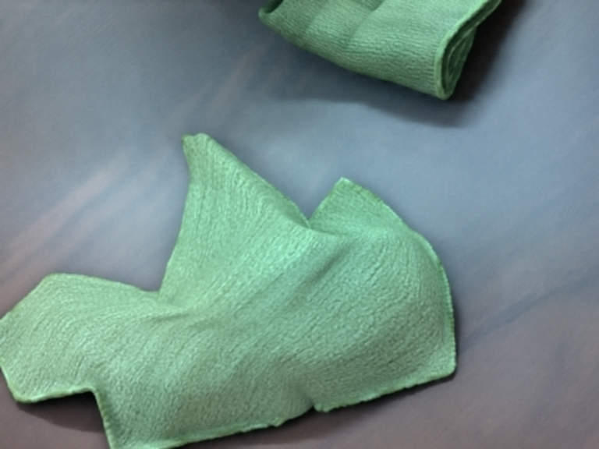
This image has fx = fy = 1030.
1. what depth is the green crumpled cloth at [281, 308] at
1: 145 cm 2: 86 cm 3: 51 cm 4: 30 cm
3
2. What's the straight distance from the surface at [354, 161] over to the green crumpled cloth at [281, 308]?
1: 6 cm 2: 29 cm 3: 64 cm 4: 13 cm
4
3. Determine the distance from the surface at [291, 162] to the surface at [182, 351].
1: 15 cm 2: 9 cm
1
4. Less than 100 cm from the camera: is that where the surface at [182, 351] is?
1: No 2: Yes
2
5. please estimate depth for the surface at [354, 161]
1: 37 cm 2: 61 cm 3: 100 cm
2
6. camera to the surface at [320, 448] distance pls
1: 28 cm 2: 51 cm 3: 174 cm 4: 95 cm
2
